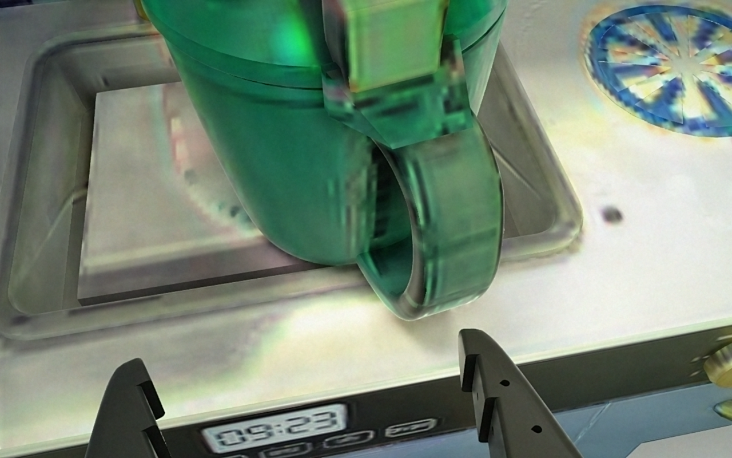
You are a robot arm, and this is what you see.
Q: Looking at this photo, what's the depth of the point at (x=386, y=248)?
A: 22.2 centimetres
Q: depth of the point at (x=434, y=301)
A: 18.1 centimetres
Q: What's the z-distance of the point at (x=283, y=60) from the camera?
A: 14.3 centimetres
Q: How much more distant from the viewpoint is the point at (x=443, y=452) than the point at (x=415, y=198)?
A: 13.3 centimetres
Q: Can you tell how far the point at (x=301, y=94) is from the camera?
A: 15.1 centimetres
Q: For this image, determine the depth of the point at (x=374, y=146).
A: 16.9 centimetres
